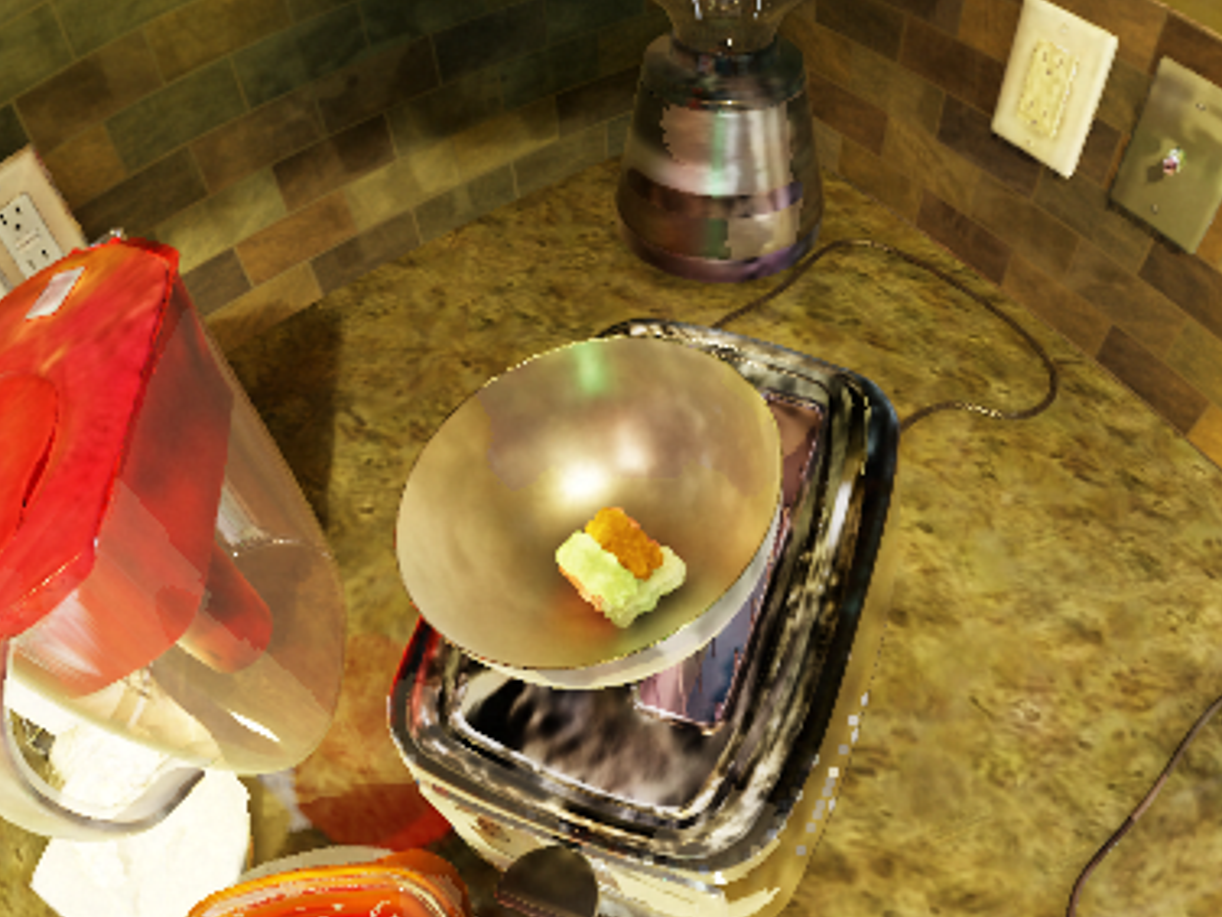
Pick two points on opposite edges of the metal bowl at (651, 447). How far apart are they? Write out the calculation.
Real size ~ 12.1 cm
Opposite edges: (508, 675), (675, 342)
Size in the image = sqrt((675 - 508)**2 + (675 - 342)**2) = 373 px
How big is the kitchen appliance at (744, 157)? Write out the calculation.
Real size ~ 15.2 cm
Opposite edges: (624, 154), (818, 160)
Size in the image = sqrt((818 - 624)**2 + (160 - 154)**2) = 194 px
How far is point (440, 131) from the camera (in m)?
0.598
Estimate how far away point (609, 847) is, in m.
0.233
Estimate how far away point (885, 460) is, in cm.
31.8
